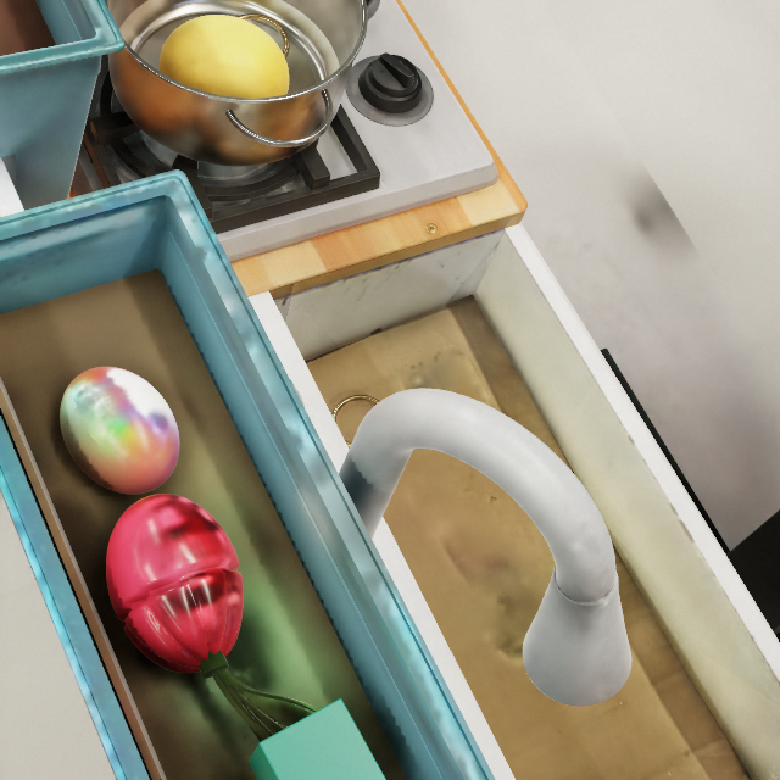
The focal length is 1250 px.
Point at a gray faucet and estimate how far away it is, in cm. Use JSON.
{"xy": [560, 651], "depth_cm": 41.4}
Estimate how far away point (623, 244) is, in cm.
144.8
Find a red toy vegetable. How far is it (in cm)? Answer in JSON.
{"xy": [189, 608], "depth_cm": 39.3}
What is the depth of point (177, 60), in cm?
59.1
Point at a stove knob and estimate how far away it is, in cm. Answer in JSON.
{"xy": [396, 92], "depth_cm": 68.6}
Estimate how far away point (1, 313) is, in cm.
46.3
